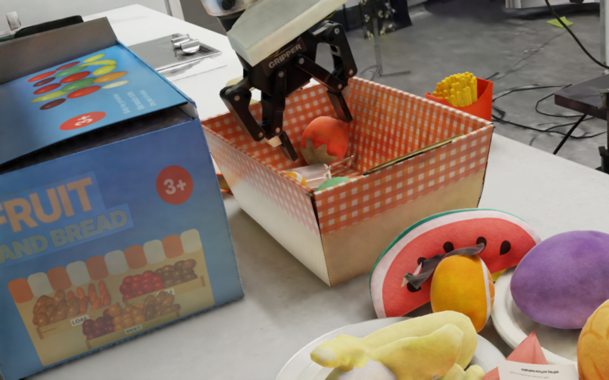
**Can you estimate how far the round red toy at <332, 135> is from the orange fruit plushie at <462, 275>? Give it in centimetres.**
around 31.4 cm

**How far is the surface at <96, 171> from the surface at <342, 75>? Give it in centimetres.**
around 31.8 cm

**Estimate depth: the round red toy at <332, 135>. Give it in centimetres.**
around 79.1 cm

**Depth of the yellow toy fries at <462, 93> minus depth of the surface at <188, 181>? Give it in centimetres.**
around 23.9 cm

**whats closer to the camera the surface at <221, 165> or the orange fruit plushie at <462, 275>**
the orange fruit plushie at <462, 275>

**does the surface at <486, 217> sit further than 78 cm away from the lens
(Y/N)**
N

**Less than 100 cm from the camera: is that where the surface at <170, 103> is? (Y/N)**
Y

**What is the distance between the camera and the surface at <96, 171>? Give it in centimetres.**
around 54.8 cm

